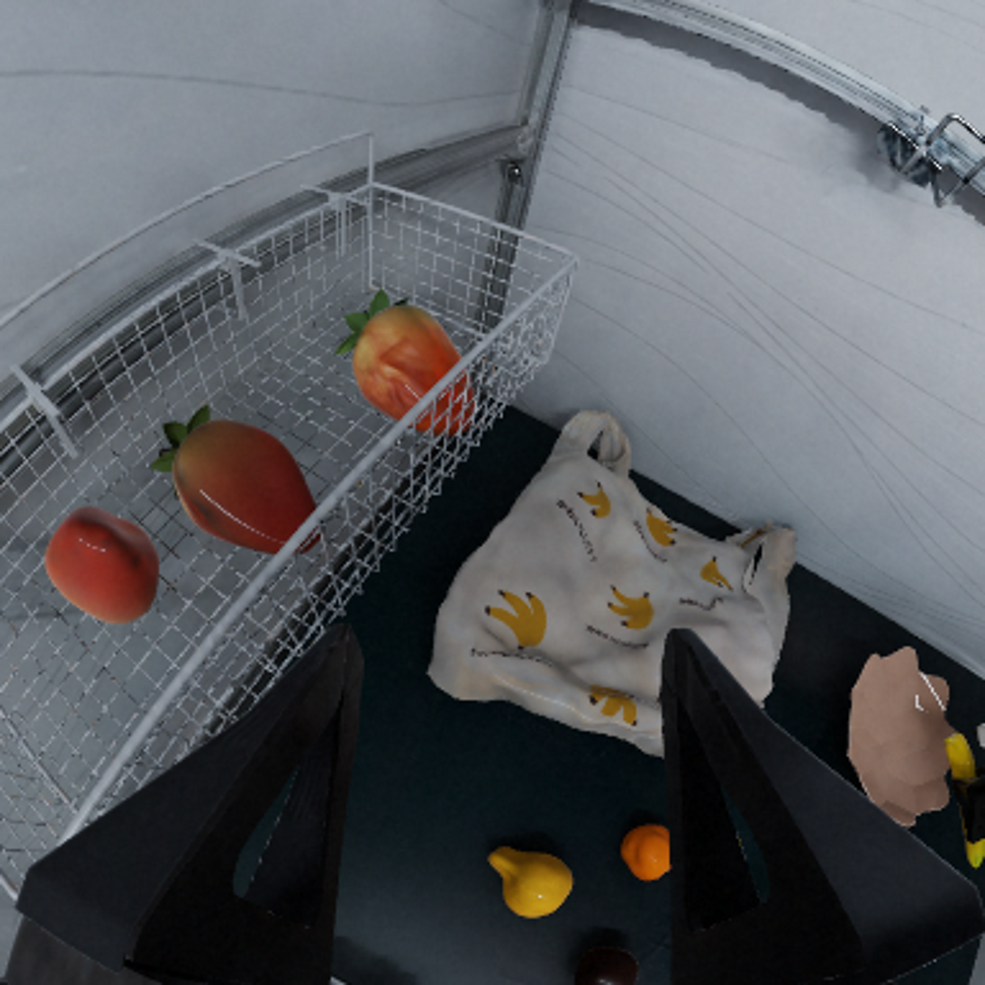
Is it the red strawberry at (401,370) or the red fruit at (257,483) that's closer to the gripper fingers? the red fruit
Which way must you shift to be aligned with the yellow fruit at (532,875): left or right? right
The spot at (378,34), left or right of the fingertips, and how much? No need to be exact. left: 9 centimetres
